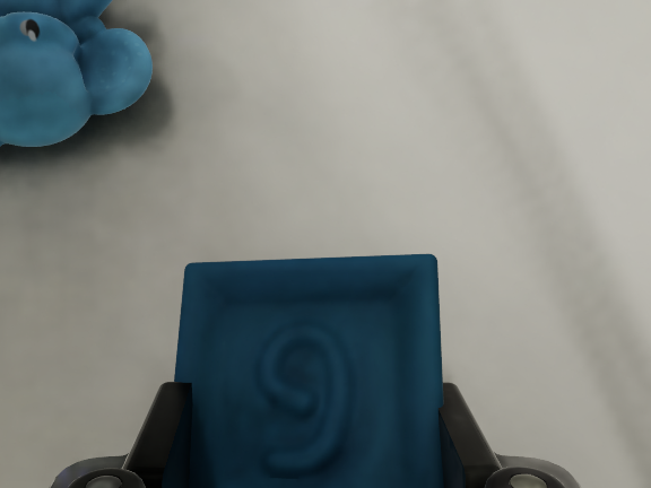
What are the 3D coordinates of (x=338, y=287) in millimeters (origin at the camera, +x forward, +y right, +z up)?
(148, 3, -9)

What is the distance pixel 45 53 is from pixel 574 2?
0.186 meters

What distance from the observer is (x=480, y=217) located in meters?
0.238

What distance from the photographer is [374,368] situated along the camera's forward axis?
14.2 cm

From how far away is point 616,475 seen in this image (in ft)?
0.698

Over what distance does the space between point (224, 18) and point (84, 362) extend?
0.132 m

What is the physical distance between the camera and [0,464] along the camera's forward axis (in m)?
0.210

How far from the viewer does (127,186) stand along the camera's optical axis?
240 mm

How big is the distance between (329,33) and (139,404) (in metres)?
0.145

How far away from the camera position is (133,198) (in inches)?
9.38

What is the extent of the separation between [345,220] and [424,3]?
9.0 centimetres

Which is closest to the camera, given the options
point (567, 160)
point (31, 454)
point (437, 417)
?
point (437, 417)

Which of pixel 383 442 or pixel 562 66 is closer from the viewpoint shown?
pixel 383 442

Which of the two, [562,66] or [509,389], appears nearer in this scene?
[509,389]

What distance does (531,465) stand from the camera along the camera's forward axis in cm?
12.0

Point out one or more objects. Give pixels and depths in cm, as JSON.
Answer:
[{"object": "light blue toy", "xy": [42, 44], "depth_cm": 22.0}]

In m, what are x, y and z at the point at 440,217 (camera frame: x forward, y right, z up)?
(0.238, 0.038, 0.009)

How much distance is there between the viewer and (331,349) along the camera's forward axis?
0.470ft
